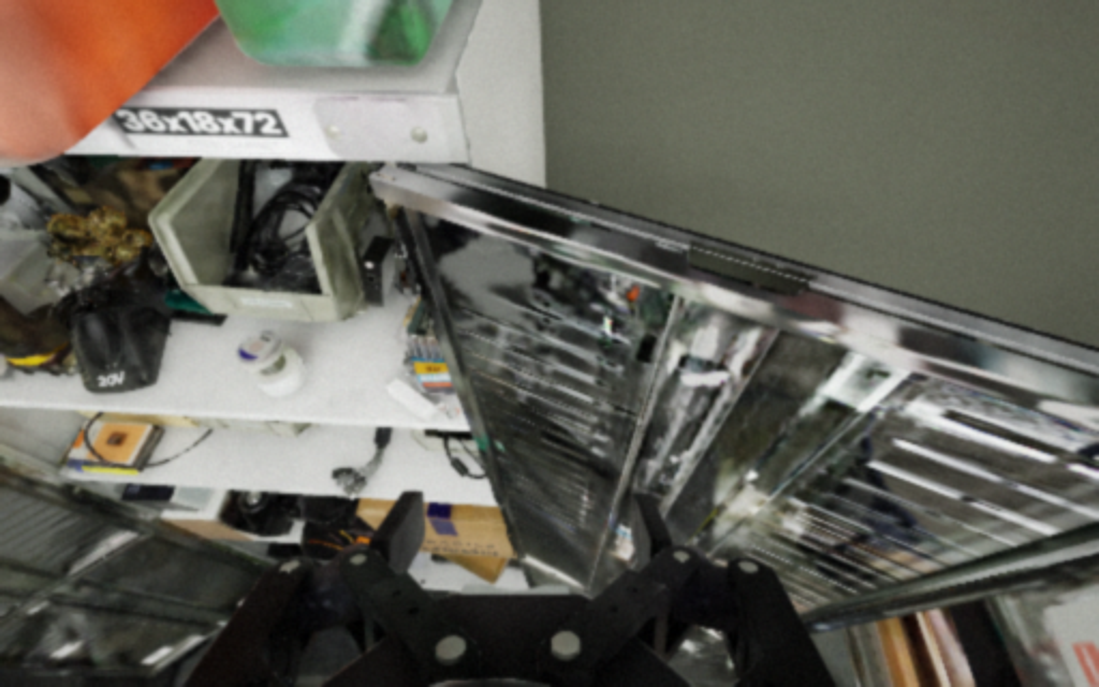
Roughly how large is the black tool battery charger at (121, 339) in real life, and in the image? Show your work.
True size ~ 11.1 cm
Edge pixels: (117, 307), (128, 392)
Size in pixels = sqrt((128 - 117)**2 + (392 - 307)**2) = 86 px
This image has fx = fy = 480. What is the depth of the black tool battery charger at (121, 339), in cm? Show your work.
Distance = focal length * true size / size in pixels = 480 * 11.1 / 86 = 62.0 cm
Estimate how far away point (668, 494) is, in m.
0.404
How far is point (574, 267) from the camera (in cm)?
25.1
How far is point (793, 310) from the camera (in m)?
0.193
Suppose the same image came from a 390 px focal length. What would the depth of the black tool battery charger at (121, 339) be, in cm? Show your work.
Distance = focal length * true size / size in pixels = 390 * 11.1 / 86 = 50.3 cm
